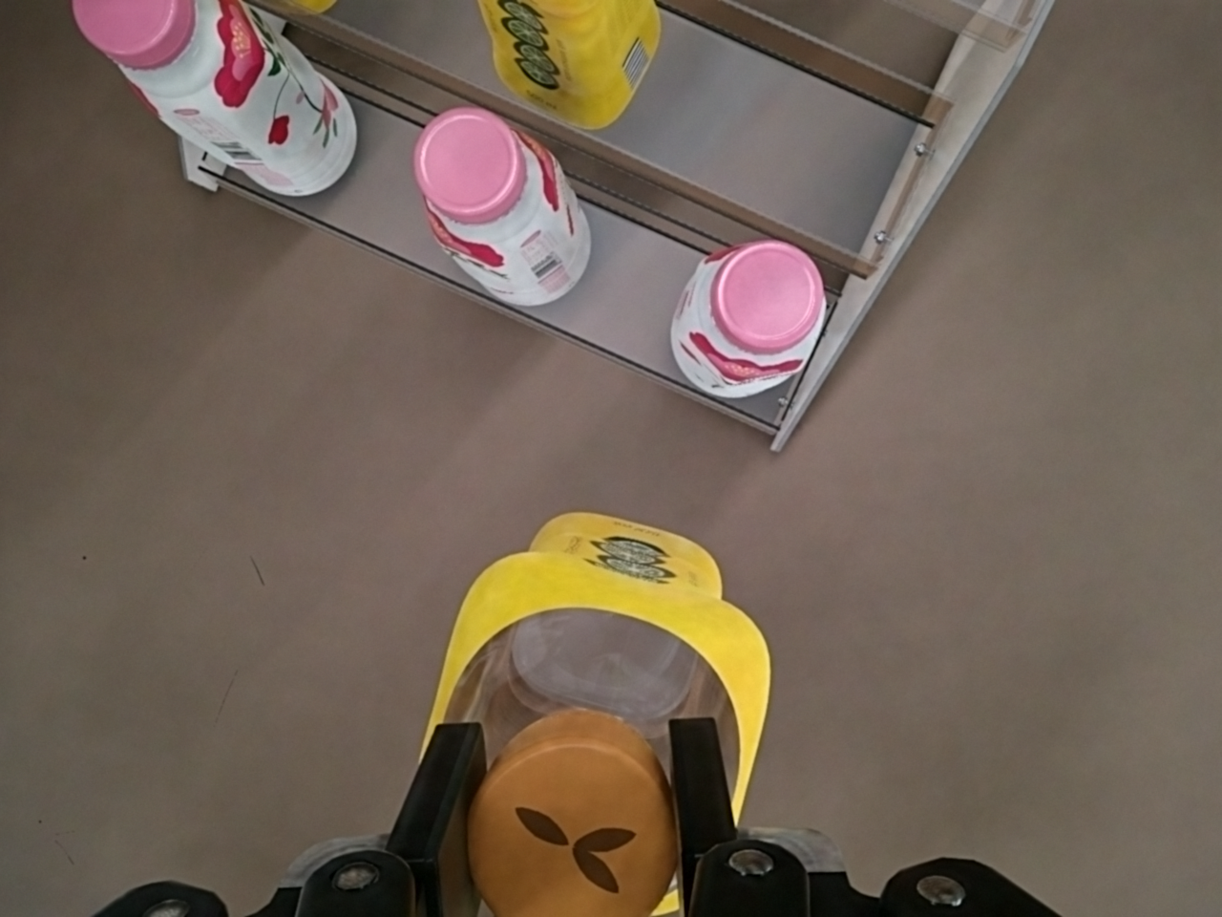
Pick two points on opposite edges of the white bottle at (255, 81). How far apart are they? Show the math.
True size ≈ 6.6 cm
Endpoints: (198, 145), (290, 43)
Size in pixels = √((290 − 198)² + (145 − 43)²) = 137 px
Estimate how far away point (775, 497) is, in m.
0.594
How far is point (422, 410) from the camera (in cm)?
60.1
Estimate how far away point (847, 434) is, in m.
0.591
